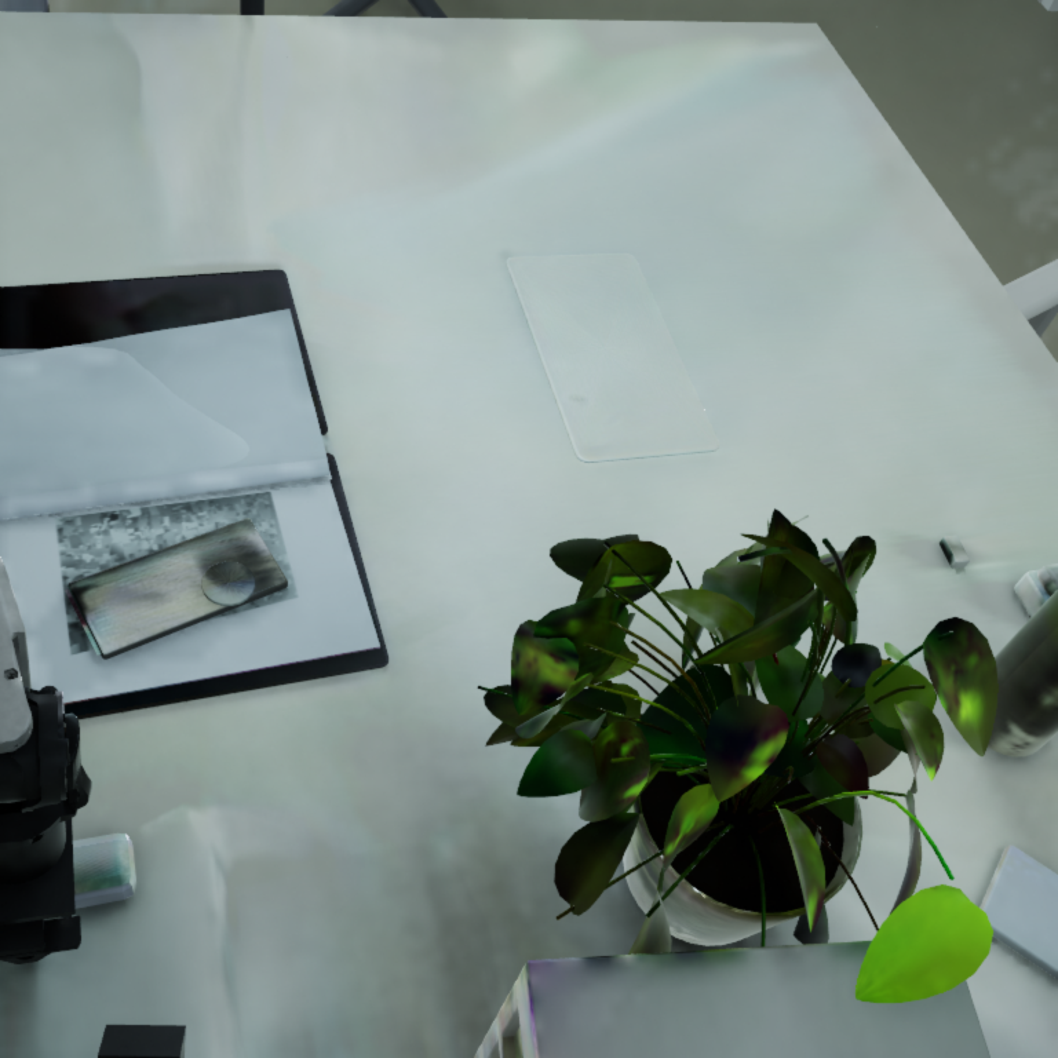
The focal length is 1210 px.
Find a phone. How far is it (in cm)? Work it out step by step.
Position in the image: (197, 586)
Edge pixels: (81, 623), (268, 549)
Apparent size = √((268 - 81)² + (623 - 549)²) = 201 px
Real size ≈ 16.2 cm
Depth = focal length · real size / apparent size = 1210 · 16.2 / 201 = 97.5 cm
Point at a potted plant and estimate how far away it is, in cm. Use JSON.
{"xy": [708, 805], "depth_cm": 72.0}
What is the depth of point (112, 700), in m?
0.944
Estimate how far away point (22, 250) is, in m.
1.223
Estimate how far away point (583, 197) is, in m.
1.440
